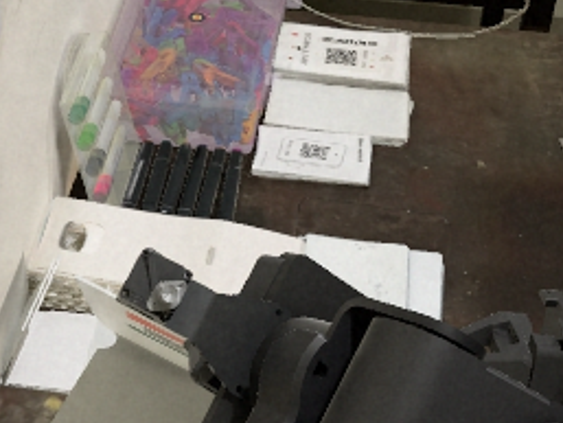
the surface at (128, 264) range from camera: 128 centimeters
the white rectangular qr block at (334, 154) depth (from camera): 149 centimeters
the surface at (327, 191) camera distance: 146 centimeters
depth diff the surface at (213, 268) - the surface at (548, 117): -31 centimeters
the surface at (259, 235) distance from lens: 133 centimeters
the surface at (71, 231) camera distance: 133 centimeters
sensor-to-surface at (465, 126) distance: 156 centimeters
